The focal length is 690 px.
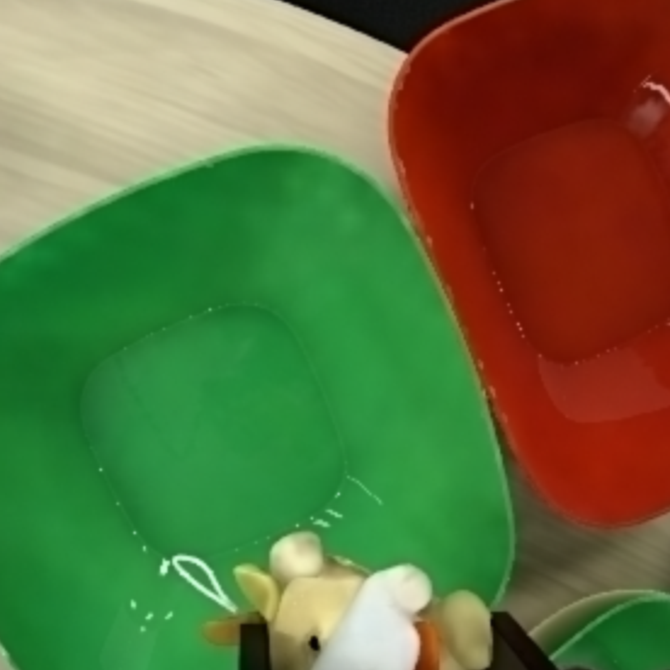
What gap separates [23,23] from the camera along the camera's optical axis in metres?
0.281

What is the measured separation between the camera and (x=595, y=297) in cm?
31.5

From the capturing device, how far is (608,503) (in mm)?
252

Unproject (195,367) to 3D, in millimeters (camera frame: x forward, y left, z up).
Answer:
(295, 60, -14)

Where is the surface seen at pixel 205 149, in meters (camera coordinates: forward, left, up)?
(0.295, 0.054, 0.083)

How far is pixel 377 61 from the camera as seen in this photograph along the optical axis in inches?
11.88

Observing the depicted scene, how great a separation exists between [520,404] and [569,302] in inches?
2.48

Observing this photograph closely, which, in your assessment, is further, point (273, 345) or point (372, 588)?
point (273, 345)

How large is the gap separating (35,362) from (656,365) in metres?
0.279

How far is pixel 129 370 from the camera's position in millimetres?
292

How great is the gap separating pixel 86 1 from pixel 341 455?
241mm

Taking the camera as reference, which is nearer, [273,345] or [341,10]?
[273,345]

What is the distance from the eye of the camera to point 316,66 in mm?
299

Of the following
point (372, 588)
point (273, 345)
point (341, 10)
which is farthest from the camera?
point (341, 10)

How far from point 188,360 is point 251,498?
68 mm

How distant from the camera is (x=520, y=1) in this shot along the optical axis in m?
0.226

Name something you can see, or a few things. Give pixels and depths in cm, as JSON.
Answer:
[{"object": "red bowl", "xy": [595, 243], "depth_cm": 31.4}, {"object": "plush toy", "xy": [333, 639], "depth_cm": 13.8}]

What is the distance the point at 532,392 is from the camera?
297mm
